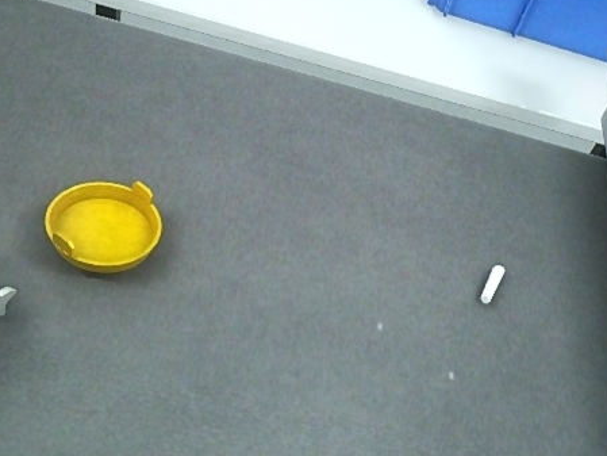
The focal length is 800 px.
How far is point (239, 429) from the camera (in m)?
0.58
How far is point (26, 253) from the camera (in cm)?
62.4
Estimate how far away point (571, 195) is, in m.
0.83
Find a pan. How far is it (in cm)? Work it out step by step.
Pixel: (99, 222)
Edges: (46, 229), (161, 226)
Span in pixels = sqrt((161 - 46)**2 + (229 - 226)**2) = 115 px
Real span ~ 8.7 cm
Depth = focal length * real span / span in pixels = 800 * 8.7 / 115 = 60.5 cm
